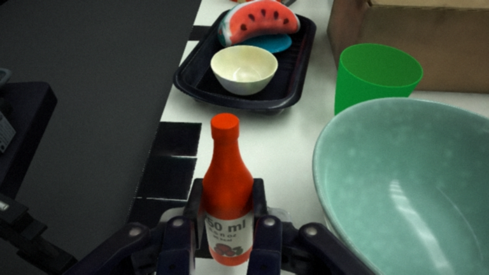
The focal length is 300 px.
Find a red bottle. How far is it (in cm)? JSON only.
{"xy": [234, 247], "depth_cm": 18.5}
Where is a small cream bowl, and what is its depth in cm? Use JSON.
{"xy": [258, 70], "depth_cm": 39.7}
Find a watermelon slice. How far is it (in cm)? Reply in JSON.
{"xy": [253, 22], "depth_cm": 41.9}
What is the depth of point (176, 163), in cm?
30.2
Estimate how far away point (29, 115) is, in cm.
34.0
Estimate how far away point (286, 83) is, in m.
0.397
